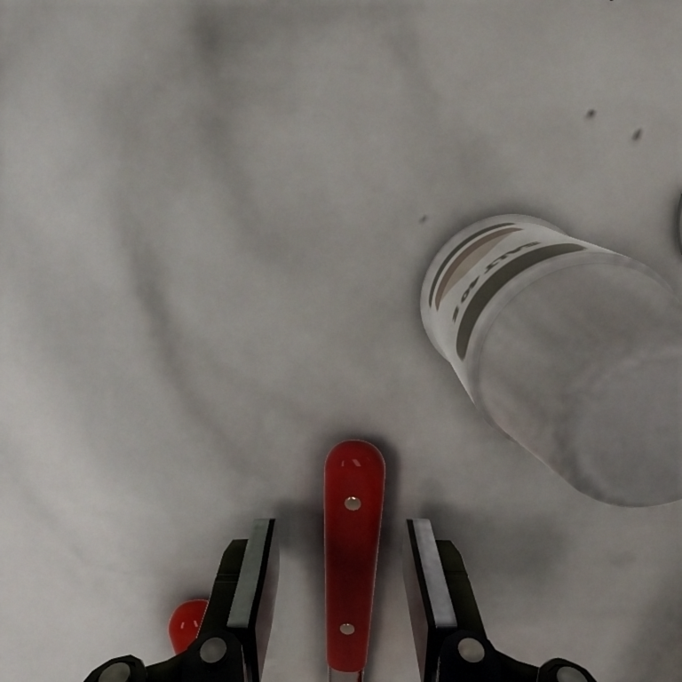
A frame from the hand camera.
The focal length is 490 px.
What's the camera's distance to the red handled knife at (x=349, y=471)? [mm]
134 mm
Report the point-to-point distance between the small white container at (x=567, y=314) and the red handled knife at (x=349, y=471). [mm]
81 mm
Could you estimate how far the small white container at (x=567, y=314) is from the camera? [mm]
70 mm
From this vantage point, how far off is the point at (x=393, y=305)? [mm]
130 mm
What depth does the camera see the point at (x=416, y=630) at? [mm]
124 mm
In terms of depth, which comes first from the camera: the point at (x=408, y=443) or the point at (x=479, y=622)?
the point at (x=479, y=622)
